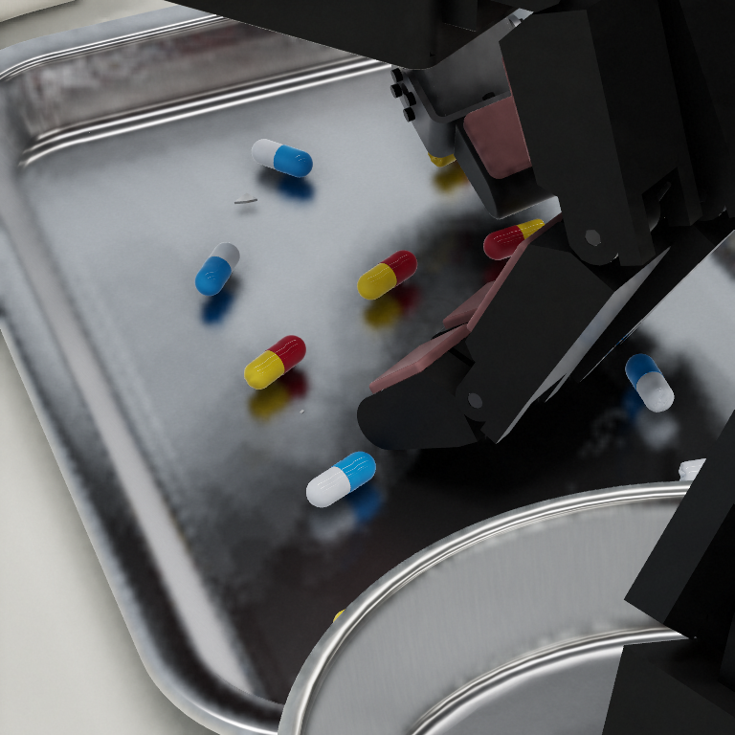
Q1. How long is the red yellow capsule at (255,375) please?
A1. about 1.8 centimeters

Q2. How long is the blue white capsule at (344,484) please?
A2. about 1.9 centimeters

